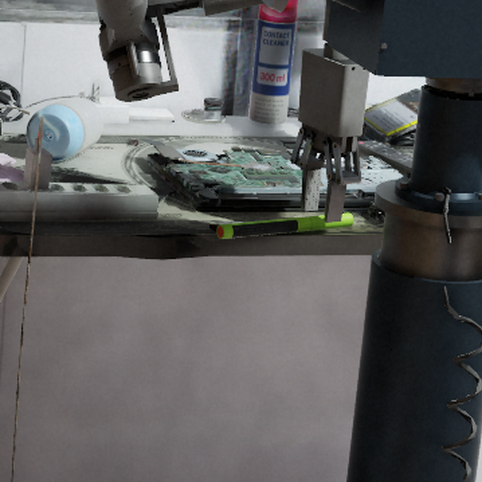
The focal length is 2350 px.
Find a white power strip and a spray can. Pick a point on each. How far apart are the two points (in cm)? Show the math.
White power strip: pixel (140, 198), depth ~ 299.1 cm
Spray can: pixel (273, 106), depth ~ 357.0 cm
Difference in the image plane ~ 21.4 cm
Depth difference = 357.0 - 299.1 = 57.9 cm
Total distance = sqrt(difference in the image plane**2 + depth difference**2) = sqrt(21.4**2 + 57.9**2) = 61.7 cm
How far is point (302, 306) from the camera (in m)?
3.741
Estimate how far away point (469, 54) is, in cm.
259.4
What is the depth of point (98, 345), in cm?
364.6
